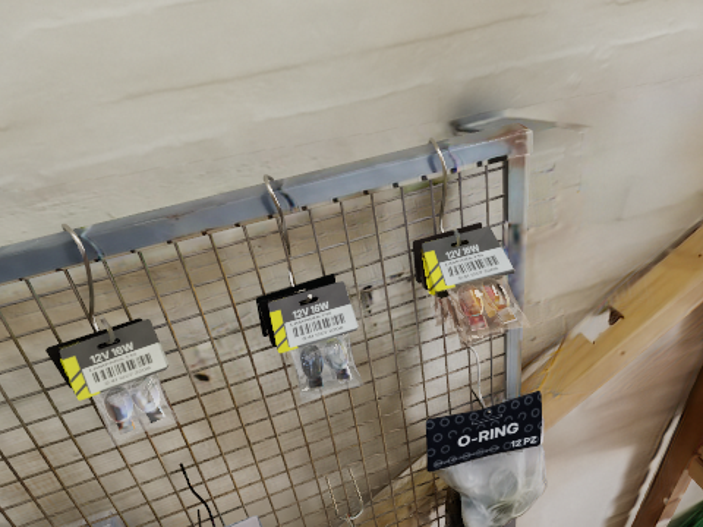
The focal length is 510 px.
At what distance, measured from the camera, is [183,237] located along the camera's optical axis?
35.3 cm

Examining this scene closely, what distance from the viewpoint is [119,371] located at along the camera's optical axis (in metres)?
0.352

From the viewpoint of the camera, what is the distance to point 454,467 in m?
0.506

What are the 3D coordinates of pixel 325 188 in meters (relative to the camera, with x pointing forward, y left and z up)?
(0.367, 0.018, 0.054)

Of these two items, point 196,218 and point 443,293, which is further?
point 443,293

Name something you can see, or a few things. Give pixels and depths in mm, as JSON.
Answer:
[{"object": "orange bulb packet", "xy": [475, 275], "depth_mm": 382}, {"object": "filled bag", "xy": [491, 483], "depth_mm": 510}]

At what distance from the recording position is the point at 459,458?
1.642ft

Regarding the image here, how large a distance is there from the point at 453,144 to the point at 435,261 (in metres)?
0.091

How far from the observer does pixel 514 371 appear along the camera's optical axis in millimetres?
518

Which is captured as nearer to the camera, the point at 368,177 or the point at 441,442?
the point at 368,177

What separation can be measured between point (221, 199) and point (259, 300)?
7.9 centimetres

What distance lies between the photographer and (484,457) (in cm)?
51.6

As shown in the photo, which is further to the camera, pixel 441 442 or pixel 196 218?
pixel 441 442

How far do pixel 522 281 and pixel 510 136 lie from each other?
0.453 feet

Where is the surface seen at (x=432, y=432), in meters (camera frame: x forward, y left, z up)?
(0.481, -0.077, -0.159)

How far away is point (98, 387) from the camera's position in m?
0.349

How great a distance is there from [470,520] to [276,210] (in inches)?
15.07

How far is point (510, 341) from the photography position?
1.630 ft
